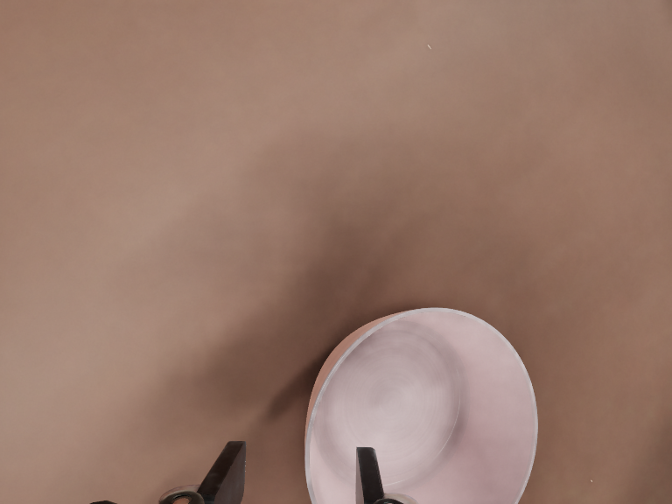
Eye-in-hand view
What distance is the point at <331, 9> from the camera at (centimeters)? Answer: approximately 20.8 cm
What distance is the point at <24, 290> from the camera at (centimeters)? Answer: approximately 16.2 cm
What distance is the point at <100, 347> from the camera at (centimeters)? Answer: approximately 17.0 cm
